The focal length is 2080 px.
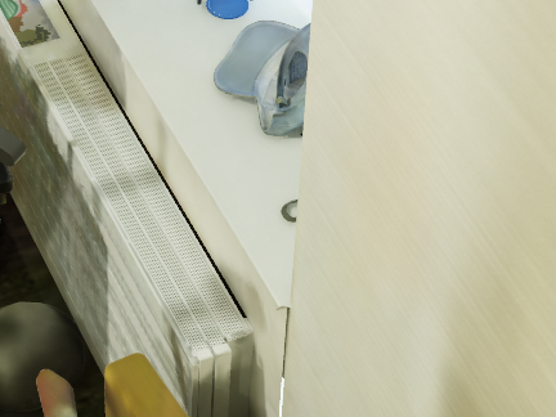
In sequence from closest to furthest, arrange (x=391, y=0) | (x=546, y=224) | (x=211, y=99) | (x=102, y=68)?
(x=546, y=224) < (x=391, y=0) < (x=211, y=99) < (x=102, y=68)

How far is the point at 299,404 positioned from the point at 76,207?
0.671 meters

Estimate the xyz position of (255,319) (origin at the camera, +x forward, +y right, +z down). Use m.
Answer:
(3.356, -0.036, 0.179)

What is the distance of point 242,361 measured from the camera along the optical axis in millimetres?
3415

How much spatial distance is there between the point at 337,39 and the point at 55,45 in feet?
4.013

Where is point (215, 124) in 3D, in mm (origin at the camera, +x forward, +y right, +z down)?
(3457, -104, -140)

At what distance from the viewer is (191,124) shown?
136.00 inches

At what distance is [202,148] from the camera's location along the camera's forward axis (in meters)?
3.415

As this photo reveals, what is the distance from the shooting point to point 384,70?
2591mm

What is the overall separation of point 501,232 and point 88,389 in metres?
1.796

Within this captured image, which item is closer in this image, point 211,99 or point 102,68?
point 211,99

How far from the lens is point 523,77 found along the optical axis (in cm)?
223.9

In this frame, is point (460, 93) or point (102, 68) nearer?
point (460, 93)

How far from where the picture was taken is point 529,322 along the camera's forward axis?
2.397 metres

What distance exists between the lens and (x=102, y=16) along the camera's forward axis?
143.13 inches

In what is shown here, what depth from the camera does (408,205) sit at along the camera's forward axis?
2.639 meters

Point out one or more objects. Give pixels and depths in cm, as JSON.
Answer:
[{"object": "blue lid", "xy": [220, 0], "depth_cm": 367.4}]

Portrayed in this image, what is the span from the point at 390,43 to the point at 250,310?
91.6 cm
